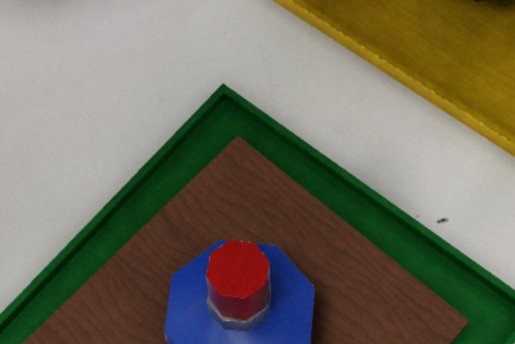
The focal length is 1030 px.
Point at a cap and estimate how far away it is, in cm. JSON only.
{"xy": [238, 286], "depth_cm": 40.7}
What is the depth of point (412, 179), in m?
0.534
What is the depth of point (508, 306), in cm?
50.3
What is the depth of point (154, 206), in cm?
51.6
